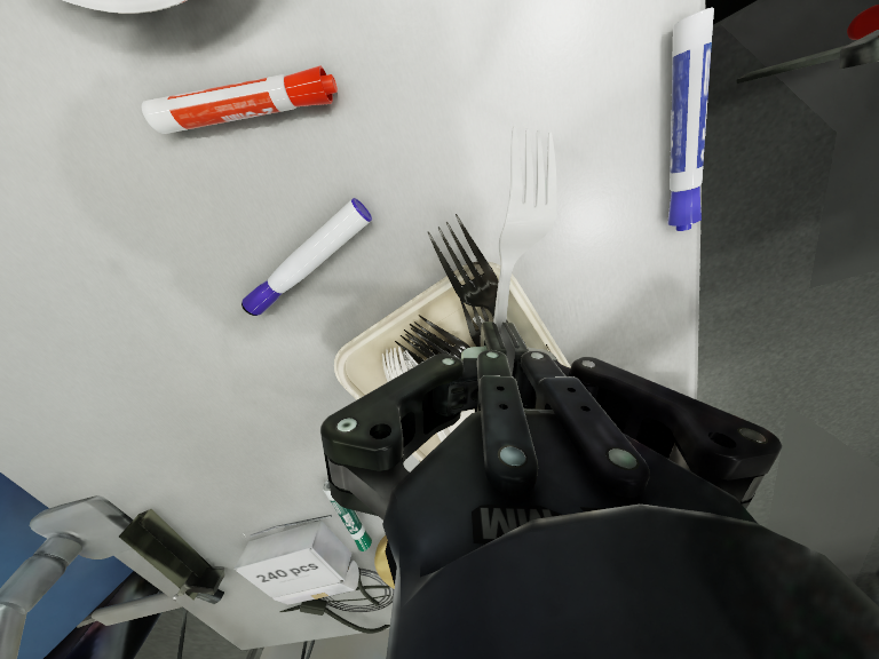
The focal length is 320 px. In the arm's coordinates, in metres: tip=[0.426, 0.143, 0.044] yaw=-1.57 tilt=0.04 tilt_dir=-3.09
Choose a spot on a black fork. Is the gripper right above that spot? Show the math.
Black fork: pixel (478, 290)
Where the gripper would land: (485, 304)
Offset right in the picture: about -0.007 m
Offset up in the picture: about 0.014 m
Picture right, in the arm's axes = (cos(yaw), sin(yaw)) = (cos(-1.57), sin(-1.57)) = (0.001, -1.000)
Picture up, in the arm's axes = (-sin(yaw), cos(yaw)) = (1.000, 0.001)
Move = offset right * picture right + offset up * picture up = -0.007 * (0.001, -1.000) + 0.014 * (1.000, 0.001) = (0.014, 0.007) m
Target = tip + move = (0.426, 0.143) + (0.014, 0.007) = (0.440, 0.150) m
Distance to move = sqrt(0.014^2 + 0.007^2) = 0.016 m
Lined up (within 0.02 m)? 0.016 < 0.02, so yes
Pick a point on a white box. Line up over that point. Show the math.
White box: pixel (280, 560)
Where the gripper would land: (485, 304)
Offset right in the picture: about -0.220 m
Offset up in the picture: about -0.339 m
Picture right, in the arm's axes = (cos(yaw), sin(yaw)) = (cos(-1.57), sin(-1.57)) = (0.001, -1.000)
Picture up, in the arm's axes = (-sin(yaw), cos(yaw)) = (1.000, 0.001)
Move = offset right * picture right + offset up * picture up = -0.220 * (0.001, -1.000) + (-0.339) * (1.000, 0.001) = (-0.339, 0.220) m
Target = tip + move = (0.426, 0.143) + (-0.339, 0.220) = (0.087, 0.363) m
Distance to move = sqrt((-0.339)^2 + 0.220^2) = 0.404 m
Lined up to begin with (within 0.02 m)? 0.404 >= 0.02, so no
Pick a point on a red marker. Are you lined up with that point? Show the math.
Red marker: pixel (182, 118)
Where the gripper would land: (485, 304)
Offset right in the picture: about -0.194 m
Offset up in the picture: about 0.110 m
Picture right, in the arm's axes = (cos(yaw), sin(yaw)) = (cos(-1.57), sin(-1.57)) = (0.001, -1.000)
Picture up, in the arm's axes = (-sin(yaw), cos(yaw)) = (1.000, 0.001)
Move = offset right * picture right + offset up * picture up = -0.194 * (0.001, -1.000) + 0.110 * (1.000, 0.001) = (0.110, 0.194) m
Target = tip + move = (0.426, 0.143) + (0.110, 0.194) = (0.536, 0.337) m
Distance to move = sqrt(0.110^2 + 0.194^2) = 0.223 m
Lined up (within 0.02 m)? 0.223 >= 0.02, so no
